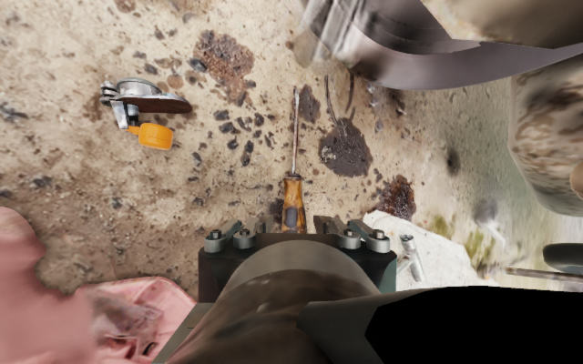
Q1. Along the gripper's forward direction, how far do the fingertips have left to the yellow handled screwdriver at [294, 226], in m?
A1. About 0.03 m.

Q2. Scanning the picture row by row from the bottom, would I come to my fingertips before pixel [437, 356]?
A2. No.

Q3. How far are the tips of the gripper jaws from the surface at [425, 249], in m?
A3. About 0.39 m.

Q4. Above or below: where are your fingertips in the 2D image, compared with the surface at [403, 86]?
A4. Below.

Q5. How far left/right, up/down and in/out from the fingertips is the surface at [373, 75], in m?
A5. Right 0.13 m, up 0.22 m, forward 0.09 m.

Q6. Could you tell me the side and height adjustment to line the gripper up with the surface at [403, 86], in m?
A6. Right 0.18 m, up 0.20 m.

